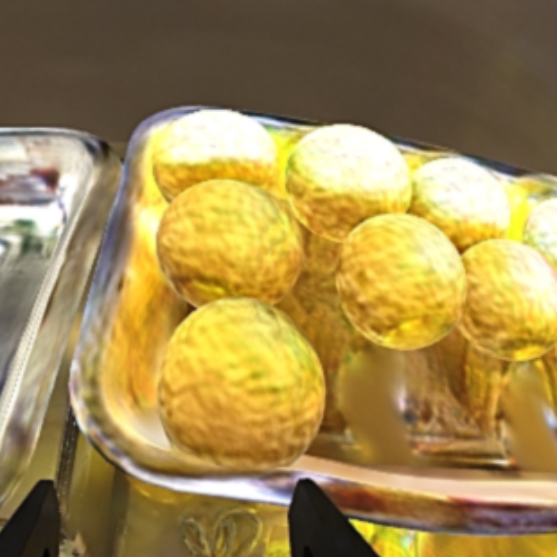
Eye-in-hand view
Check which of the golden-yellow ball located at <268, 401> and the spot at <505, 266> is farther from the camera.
spot at <505, 266>

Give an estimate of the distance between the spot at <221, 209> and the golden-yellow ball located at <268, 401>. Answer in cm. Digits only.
7.0

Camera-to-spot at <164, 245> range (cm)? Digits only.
18.2

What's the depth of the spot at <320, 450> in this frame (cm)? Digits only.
18.1

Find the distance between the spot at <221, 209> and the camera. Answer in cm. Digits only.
17.5

